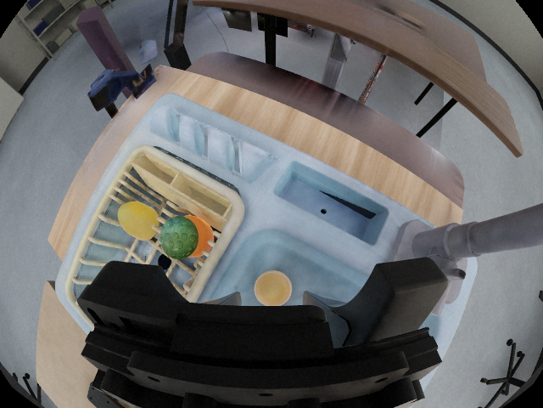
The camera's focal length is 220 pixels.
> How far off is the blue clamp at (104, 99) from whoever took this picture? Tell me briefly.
Maybe 246 mm.
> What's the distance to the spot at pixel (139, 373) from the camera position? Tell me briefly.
Around 26 mm.
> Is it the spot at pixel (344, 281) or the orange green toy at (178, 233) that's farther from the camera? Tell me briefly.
It's the spot at pixel (344, 281).
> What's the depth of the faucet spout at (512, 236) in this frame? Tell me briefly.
58 mm, roughly.
